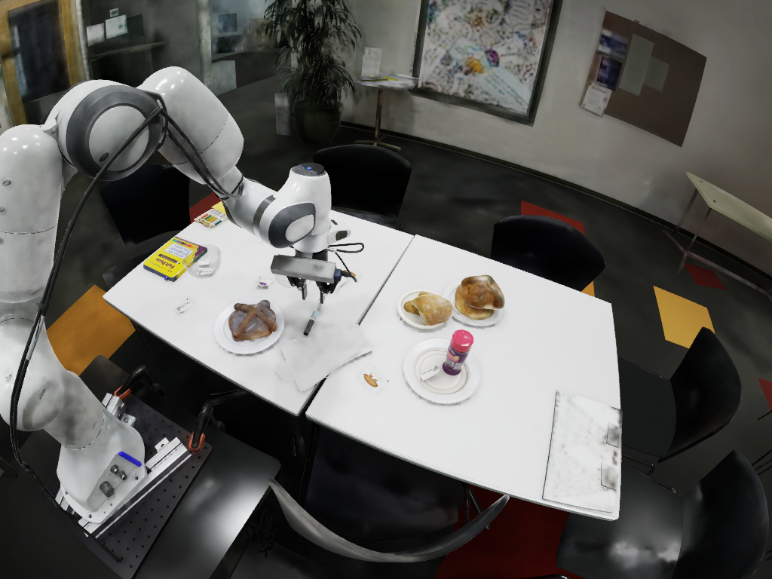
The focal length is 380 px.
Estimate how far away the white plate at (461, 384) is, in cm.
91.6
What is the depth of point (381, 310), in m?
1.02
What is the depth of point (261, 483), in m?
0.64
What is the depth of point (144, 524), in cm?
51.4
